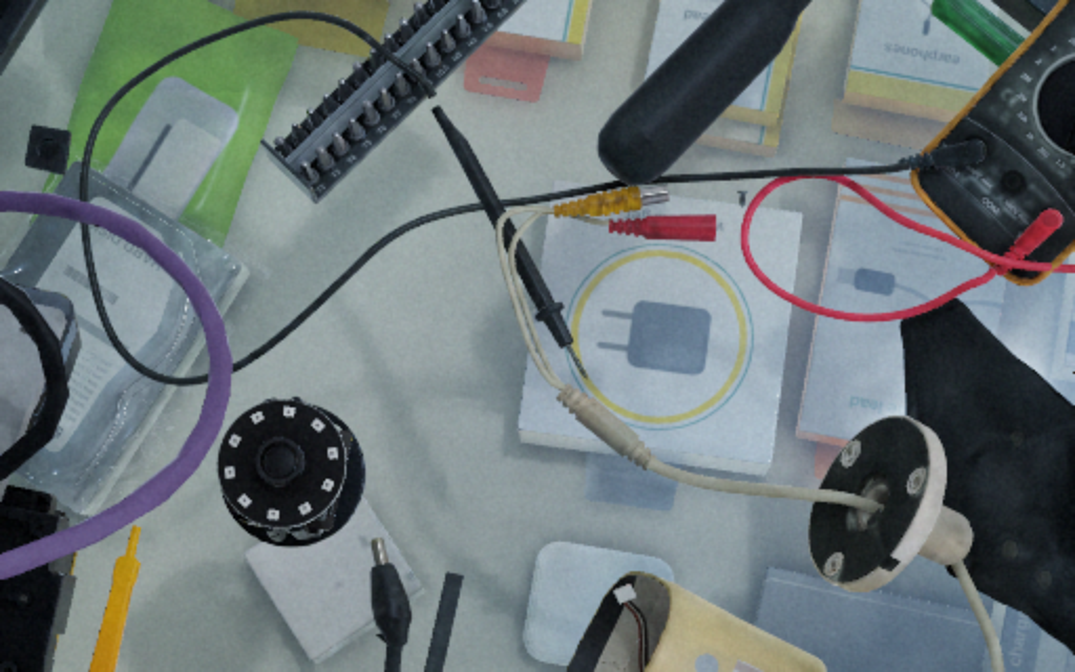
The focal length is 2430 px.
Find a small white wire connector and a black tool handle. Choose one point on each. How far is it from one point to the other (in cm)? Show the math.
Small white wire connector: pixel (624, 595), depth: about 91.0 cm
Black tool handle: pixel (721, 45), depth: about 94.9 cm
Offset in the image plane: about 21.4 cm
Depth offset = 94.9 - 91.0 = 3.9 cm
Straight-line distance = sqrt(offset in the image plane^2 + depth offset^2) = sqrt(21.4^2 + 3.9^2) = 21.8 cm
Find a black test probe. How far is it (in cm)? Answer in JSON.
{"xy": [555, 309], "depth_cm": 95.8}
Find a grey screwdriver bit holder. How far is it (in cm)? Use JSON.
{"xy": [387, 106], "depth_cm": 97.2}
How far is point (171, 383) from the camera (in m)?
0.963
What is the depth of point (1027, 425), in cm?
94.5
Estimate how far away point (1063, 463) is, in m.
0.939
